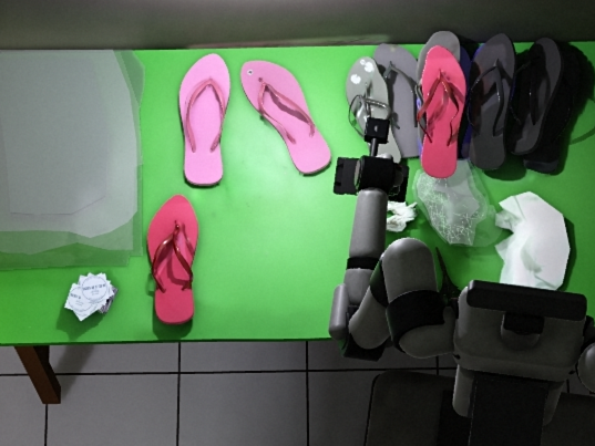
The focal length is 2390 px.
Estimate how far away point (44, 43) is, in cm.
452.0
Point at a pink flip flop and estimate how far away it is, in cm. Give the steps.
Pixel: (437, 94)
Endpoints: (432, 177), (448, 49)
Size in pixels = sqrt((448 - 432)**2 + (177 - 49)**2) = 129 px
Actual size ~ 23.7 cm
Distance from the camera = focal length * actual size / size in pixels = 2390 * 23.7 / 129 = 439.1 cm
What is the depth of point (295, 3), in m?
4.363
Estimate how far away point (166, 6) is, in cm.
436.2
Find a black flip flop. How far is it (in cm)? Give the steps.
Pixel: (541, 84)
Endpoints: (512, 153), (551, 38)
Size in pixels = sqrt((551 - 512)**2 + (153 - 38)**2) = 121 px
Actual size ~ 23.8 cm
Distance from the camera = focal length * actual size / size in pixels = 2390 * 23.8 / 121 = 470.1 cm
